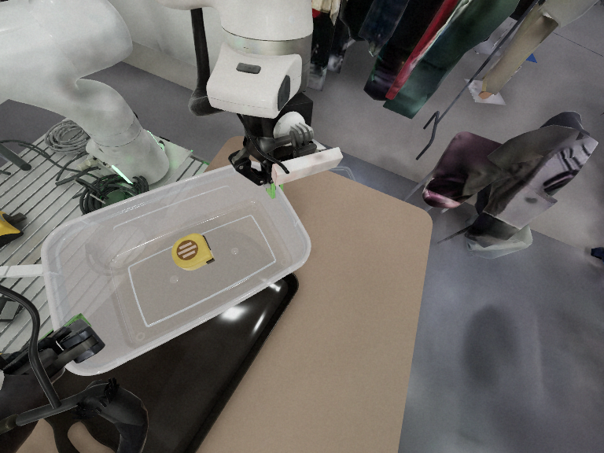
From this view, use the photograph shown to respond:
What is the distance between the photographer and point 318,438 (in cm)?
39.6

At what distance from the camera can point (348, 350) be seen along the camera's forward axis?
45.8cm

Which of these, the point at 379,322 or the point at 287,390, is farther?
the point at 379,322

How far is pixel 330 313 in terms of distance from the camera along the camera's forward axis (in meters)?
0.482

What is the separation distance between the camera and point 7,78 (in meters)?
0.354

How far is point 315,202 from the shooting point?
588mm

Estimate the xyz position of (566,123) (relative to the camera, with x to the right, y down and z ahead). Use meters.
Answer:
(1.105, -0.432, 0.953)

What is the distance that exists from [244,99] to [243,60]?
0.139ft

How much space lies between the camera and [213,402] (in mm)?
392

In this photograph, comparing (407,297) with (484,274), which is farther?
(484,274)

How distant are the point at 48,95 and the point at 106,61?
0.116 meters

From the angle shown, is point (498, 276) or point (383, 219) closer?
point (383, 219)

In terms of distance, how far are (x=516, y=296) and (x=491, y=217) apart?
776mm

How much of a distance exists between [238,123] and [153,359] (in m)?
1.797

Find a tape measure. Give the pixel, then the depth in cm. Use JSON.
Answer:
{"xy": [192, 259], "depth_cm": 38.4}

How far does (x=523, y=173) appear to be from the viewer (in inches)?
39.29

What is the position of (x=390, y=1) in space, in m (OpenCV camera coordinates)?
(0.393, -1.002, 1.015)

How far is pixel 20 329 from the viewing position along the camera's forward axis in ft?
1.665
